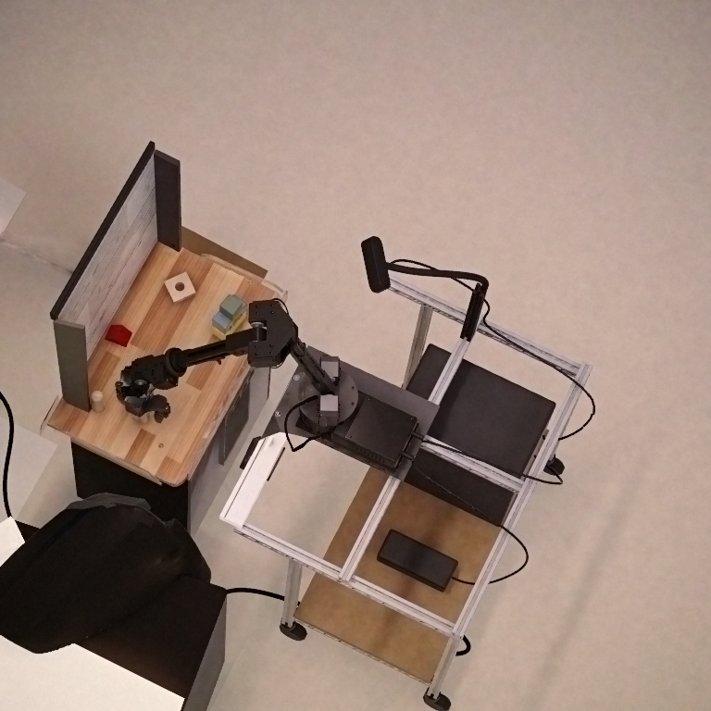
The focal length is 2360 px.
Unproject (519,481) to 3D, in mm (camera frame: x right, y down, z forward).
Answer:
(281, 216, 4036)

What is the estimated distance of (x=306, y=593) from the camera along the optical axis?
14.151ft

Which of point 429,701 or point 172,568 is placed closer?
point 172,568

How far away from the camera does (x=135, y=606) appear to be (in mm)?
3950

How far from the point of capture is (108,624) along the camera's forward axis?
3.939 meters

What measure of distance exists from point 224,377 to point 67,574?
45.7cm

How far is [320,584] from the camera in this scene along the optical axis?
4321 mm

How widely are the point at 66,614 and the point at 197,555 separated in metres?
0.253

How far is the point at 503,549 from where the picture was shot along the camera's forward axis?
156.30 inches

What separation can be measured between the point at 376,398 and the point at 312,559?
0.298m

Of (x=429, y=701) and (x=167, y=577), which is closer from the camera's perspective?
(x=167, y=577)

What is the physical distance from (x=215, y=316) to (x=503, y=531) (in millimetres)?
613

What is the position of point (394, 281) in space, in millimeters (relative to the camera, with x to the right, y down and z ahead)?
(69, -130, 4160)

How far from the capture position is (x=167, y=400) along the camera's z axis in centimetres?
394.1

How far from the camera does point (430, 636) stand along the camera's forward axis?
14.104 ft

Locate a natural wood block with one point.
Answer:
(183, 294)

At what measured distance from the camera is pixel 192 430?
4025 mm
